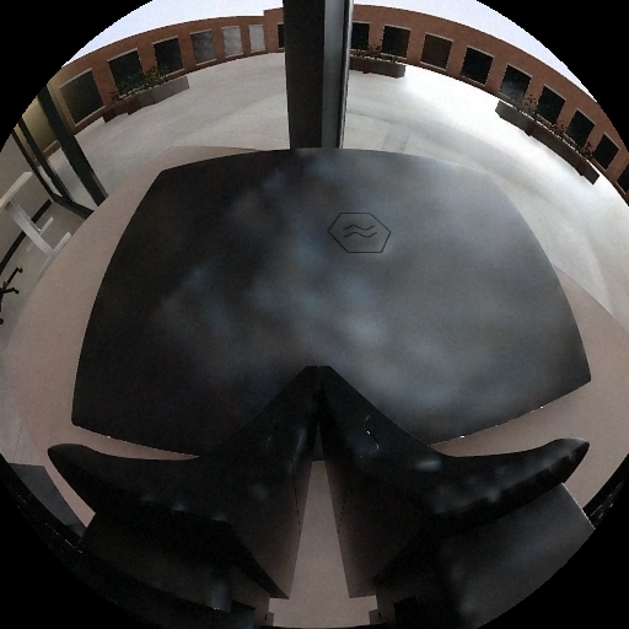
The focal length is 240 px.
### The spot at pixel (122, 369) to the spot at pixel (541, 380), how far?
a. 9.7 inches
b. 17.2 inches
a

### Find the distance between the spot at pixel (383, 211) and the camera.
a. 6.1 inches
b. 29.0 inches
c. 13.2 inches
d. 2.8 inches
a

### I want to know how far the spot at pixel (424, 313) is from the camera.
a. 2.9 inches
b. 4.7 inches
b

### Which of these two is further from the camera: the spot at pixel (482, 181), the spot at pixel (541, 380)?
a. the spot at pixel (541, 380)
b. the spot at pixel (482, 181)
b

